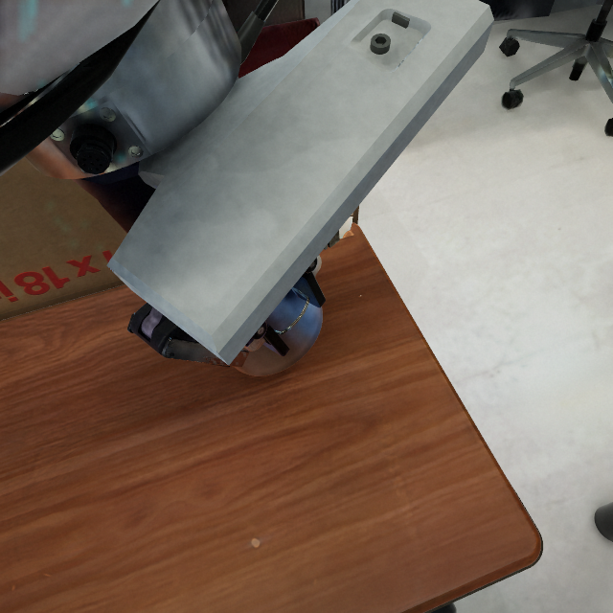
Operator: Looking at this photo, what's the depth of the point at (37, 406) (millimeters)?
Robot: 393
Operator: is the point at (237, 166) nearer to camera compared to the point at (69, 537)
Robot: Yes.
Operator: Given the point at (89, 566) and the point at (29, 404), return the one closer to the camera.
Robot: point at (89, 566)
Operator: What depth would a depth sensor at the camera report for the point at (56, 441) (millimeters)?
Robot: 376
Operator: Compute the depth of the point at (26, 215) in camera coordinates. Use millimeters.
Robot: 375
